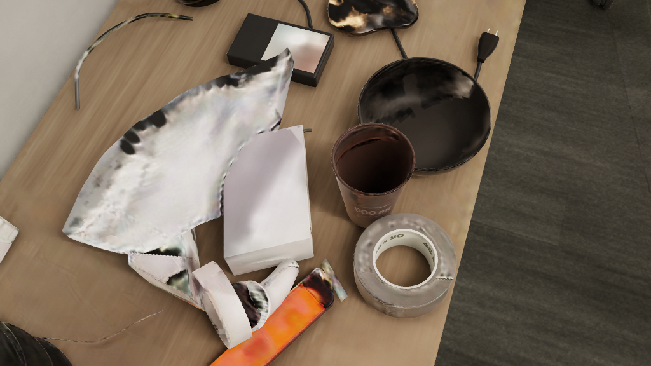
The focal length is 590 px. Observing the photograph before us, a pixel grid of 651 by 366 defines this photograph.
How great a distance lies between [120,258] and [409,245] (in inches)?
14.30

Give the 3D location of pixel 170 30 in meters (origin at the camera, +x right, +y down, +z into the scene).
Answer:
(-0.239, -0.234, 0.900)

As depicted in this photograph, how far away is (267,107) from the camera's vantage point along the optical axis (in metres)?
0.738

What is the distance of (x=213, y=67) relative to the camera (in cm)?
86.6

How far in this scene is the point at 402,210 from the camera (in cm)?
75.2

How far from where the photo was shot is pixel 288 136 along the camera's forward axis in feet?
2.387

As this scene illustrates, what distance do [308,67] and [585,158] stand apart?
1053 mm

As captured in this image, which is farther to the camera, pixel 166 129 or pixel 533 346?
pixel 533 346

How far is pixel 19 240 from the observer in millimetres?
753

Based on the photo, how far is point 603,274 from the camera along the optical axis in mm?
1439

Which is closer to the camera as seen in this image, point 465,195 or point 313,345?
point 313,345

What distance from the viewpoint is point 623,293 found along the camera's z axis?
4.647 ft

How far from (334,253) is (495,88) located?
1.102 feet

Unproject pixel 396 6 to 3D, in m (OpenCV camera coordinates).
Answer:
(0.106, -0.263, 0.872)

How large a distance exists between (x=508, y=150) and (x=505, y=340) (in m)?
0.519

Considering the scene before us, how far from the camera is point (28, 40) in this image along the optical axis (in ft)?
2.666

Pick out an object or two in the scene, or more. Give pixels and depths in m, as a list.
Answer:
- grey tape roll [424, 295]: 0.651 m
- brown cup [365, 152]: 0.696 m
- white box [252, 203]: 0.689 m
- black bowl [440, 106]: 0.812 m
- white ring [220, 297]: 0.605 m
- white plastic bag [187, 153]: 0.690 m

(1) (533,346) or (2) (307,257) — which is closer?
(2) (307,257)
